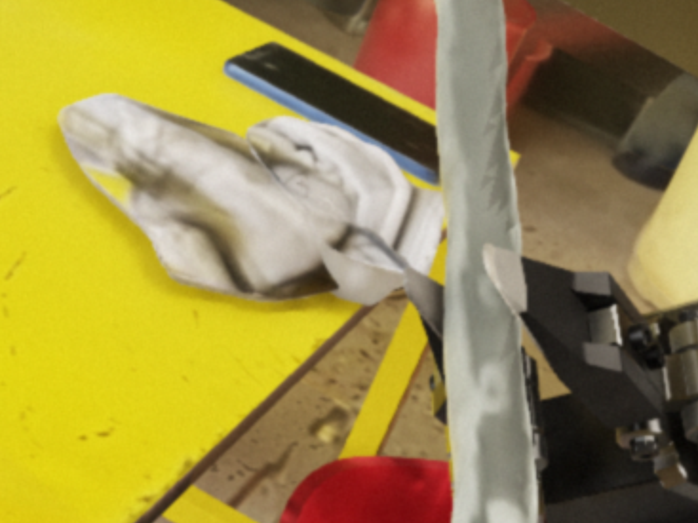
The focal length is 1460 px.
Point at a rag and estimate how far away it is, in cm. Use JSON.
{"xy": [179, 187], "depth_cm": 68.9}
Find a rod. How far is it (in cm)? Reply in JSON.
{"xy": [485, 394], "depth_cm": 23.5}
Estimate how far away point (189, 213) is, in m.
0.676
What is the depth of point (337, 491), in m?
1.037
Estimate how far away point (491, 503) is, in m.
0.224
